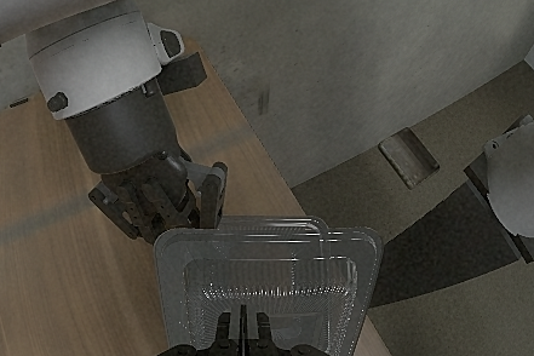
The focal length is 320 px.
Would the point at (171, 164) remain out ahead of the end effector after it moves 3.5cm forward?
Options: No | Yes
Yes
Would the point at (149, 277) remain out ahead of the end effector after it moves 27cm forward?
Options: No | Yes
No
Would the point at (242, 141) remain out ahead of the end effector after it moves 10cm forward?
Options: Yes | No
Yes
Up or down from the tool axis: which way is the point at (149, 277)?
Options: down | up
down
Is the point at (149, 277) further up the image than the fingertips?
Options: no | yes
yes
